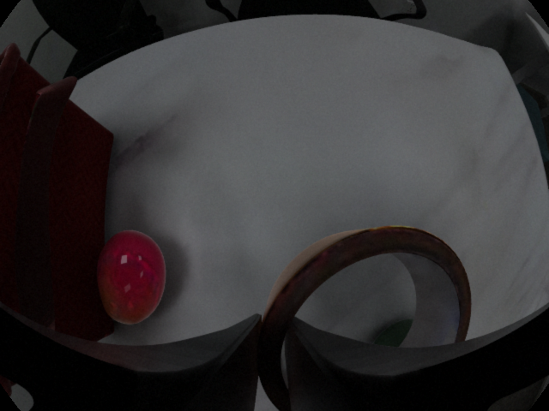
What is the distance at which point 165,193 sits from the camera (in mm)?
204

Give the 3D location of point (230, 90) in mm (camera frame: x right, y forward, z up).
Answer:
(-47, 213, 122)

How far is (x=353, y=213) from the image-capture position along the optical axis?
19.9 centimetres

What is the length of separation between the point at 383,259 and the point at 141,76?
349 millimetres

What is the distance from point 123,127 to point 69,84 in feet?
0.473

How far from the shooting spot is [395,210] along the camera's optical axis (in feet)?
0.650

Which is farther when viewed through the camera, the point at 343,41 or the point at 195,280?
the point at 343,41

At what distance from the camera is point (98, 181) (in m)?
0.183

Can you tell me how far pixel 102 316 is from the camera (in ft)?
0.554

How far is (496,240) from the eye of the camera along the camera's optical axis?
0.627ft

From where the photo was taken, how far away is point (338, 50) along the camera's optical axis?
0.218m

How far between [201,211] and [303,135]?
0.120 m

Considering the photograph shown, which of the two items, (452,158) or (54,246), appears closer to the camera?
(54,246)

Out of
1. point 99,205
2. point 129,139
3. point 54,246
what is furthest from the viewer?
point 129,139

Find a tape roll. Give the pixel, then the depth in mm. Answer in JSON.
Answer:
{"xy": [425, 253], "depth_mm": 68}

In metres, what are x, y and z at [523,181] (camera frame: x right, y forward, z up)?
(0.397, 0.198, 0.039)

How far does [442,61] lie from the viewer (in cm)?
21.7

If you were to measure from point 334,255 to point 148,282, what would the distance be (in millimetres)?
149
